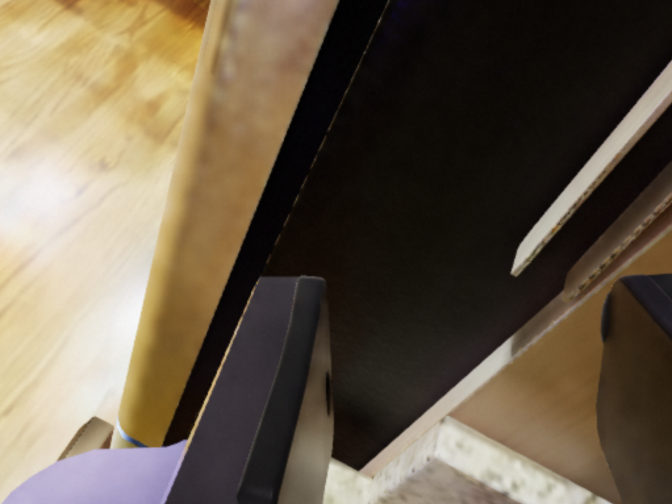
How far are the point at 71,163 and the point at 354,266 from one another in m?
1.375

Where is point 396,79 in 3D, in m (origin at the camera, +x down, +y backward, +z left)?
(-0.060, -0.241, -0.021)

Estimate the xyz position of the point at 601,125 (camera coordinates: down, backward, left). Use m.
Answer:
(-0.041, -0.223, -0.087)

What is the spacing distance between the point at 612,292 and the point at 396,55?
0.583 ft

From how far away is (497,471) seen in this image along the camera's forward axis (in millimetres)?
335

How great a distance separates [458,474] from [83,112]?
4.970 ft

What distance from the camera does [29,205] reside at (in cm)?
146.4

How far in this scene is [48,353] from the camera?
51.52 inches

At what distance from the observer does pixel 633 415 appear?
66 mm

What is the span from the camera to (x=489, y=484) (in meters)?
0.330

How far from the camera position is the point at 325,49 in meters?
0.251

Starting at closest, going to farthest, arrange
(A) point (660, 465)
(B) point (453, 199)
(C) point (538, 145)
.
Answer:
(A) point (660, 465), (C) point (538, 145), (B) point (453, 199)

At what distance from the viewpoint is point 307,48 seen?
249mm

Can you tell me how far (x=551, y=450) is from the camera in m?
0.333

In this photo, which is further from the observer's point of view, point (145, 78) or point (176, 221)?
point (145, 78)

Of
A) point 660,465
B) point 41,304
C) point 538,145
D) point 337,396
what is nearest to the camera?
point 660,465

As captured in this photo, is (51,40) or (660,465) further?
(51,40)

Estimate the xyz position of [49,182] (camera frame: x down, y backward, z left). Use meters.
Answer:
(-0.147, -1.509, 0.602)

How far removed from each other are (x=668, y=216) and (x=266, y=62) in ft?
0.499

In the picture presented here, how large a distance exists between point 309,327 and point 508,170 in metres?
0.202

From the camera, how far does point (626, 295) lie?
6.8 cm

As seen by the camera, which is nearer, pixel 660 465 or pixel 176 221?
pixel 660 465
